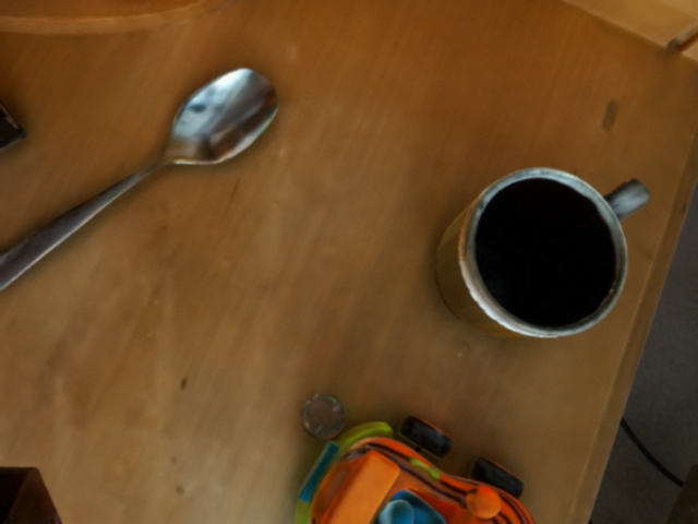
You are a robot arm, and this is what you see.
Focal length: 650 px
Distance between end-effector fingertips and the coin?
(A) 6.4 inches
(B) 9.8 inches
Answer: (B) 9.8 inches
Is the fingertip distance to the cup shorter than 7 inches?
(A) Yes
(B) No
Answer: (B) No
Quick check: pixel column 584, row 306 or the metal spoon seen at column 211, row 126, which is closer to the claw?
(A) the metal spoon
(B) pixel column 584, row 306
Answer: (B) pixel column 584, row 306
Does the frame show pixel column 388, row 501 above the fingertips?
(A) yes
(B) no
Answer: (B) no
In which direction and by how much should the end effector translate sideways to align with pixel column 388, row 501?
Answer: 0.6 inches right
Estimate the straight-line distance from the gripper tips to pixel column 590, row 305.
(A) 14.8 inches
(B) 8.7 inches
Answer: (B) 8.7 inches
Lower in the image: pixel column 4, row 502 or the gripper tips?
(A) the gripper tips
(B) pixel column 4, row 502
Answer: (B) pixel column 4, row 502
